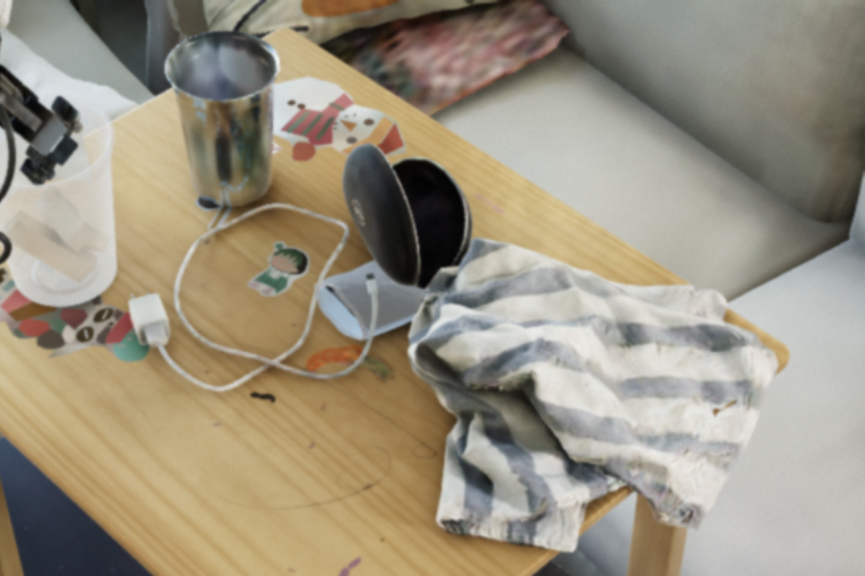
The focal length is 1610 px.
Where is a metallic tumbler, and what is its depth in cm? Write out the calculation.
Position in the image: (240, 143)
Endpoints: (222, 30), (222, 205)
Apparent size = 205 − 30 = 175 px
Real size ≈ 14.4 cm
Distance from the camera = focal length × real size ÷ apparent size = 1610 × 14.4 ÷ 175 = 132.5 cm
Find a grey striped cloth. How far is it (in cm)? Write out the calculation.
Position in the image: (526, 438)
Endpoints: (415, 373), (744, 448)
Apparent size = √((744 − 415)² + (448 − 373)²) = 337 px
Real size ≈ 26.3 cm
Distance from the camera = focal length × real size ÷ apparent size = 1610 × 26.3 ÷ 337 = 125.6 cm
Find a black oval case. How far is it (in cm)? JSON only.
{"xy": [425, 211], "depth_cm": 135.2}
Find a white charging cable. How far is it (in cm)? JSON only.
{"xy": [154, 335], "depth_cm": 126.4}
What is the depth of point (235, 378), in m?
1.261
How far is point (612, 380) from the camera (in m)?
1.217
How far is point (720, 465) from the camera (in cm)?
122.6
